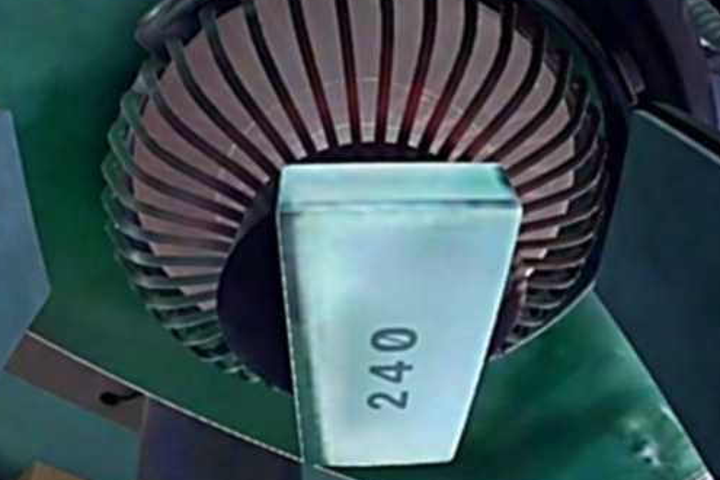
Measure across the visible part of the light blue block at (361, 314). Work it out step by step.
Actual size ≈ 4.2 cm
Edge pixels: (286, 314), (496, 314)
Apparent size = 496 - 286 = 210 px
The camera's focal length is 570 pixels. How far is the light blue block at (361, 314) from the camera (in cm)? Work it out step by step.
Distance = focal length · actual size / apparent size = 570 · 4.2 / 210 = 11.4 cm
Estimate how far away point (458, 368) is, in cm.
12.2
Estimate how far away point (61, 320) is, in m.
0.226
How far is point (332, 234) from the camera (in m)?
0.097
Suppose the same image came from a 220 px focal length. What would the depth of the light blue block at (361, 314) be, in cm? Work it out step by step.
Distance = focal length · actual size / apparent size = 220 · 4.2 / 210 = 4.4 cm
